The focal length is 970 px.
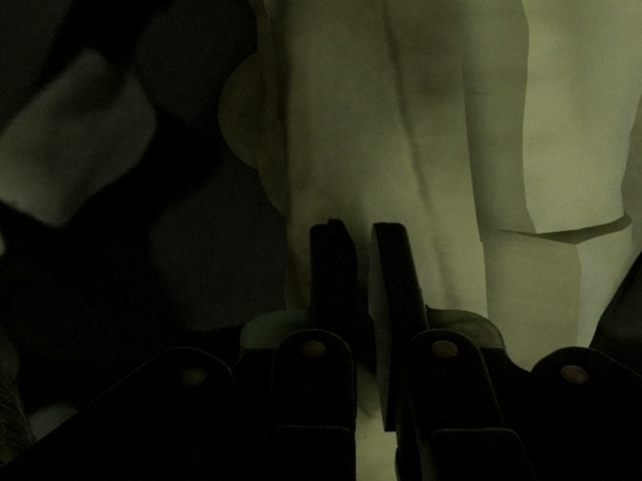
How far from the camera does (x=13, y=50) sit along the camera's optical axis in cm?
34.9

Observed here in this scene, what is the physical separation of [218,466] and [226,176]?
0.260m

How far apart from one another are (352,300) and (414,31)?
0.237ft

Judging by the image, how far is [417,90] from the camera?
0.210 metres

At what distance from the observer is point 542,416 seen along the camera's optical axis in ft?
0.471

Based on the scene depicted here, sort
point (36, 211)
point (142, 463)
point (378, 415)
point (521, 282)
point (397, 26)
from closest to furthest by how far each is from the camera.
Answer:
point (142, 463) → point (378, 415) → point (397, 26) → point (521, 282) → point (36, 211)

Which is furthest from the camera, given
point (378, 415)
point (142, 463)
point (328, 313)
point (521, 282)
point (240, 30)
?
point (240, 30)

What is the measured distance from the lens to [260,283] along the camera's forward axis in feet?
1.402

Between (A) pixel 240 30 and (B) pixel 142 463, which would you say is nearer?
(B) pixel 142 463

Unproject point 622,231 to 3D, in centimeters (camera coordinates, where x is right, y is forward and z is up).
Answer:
(7.4, 24.0, 0.2)

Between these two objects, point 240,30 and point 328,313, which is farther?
point 240,30

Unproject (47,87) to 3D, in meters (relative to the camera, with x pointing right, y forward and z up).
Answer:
(-0.106, 0.370, 0.059)

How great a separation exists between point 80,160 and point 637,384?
0.293 metres

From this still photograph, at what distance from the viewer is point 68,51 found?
0.362 m

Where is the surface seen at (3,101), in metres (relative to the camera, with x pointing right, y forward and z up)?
(-0.123, 0.367, 0.054)

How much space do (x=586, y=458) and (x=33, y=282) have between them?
341 mm

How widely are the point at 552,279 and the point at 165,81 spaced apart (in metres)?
0.197

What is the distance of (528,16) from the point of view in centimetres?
21.3

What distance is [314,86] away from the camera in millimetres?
214

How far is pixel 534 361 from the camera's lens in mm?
234

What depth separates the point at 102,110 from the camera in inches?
14.78

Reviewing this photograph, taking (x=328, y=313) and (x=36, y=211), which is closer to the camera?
(x=328, y=313)

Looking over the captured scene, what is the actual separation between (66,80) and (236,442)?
25.7cm
